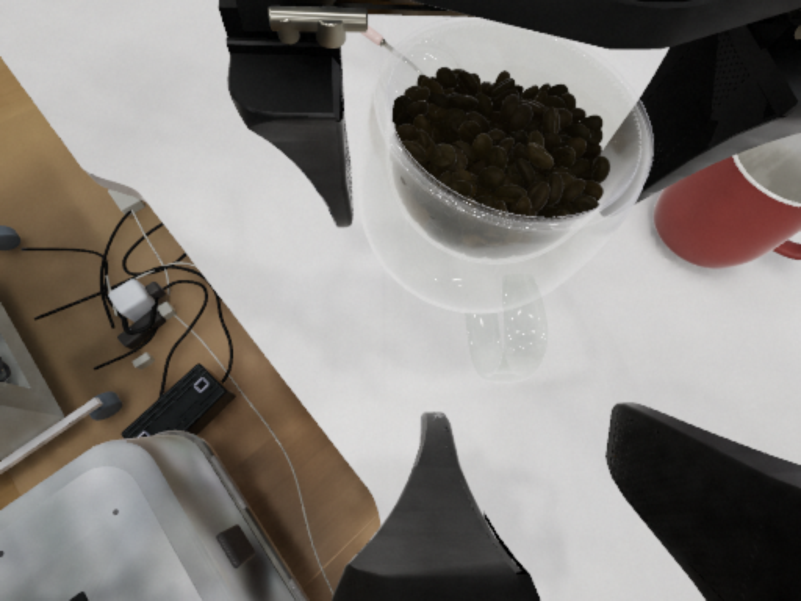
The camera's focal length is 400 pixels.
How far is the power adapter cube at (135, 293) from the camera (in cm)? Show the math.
Physical size ≈ 9.2 cm
Edges: (127, 281), (149, 312)
Size in the image = √((149 - 127)² + (312 - 281)²) = 38 px
Distance = focal length × physical size / size in the image = 400 × 9.2 / 38 = 96.8 cm
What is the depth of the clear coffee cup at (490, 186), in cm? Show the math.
Physical size ≈ 8.2 cm
Edges: (364, 113), (599, 249)
Size in the image = √((599 - 364)² + (249 - 113)²) = 272 px
Distance = focal length × physical size / size in the image = 400 × 8.2 / 272 = 12.1 cm
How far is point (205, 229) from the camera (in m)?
0.33
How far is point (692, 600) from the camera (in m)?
0.25
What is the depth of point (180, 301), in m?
1.09
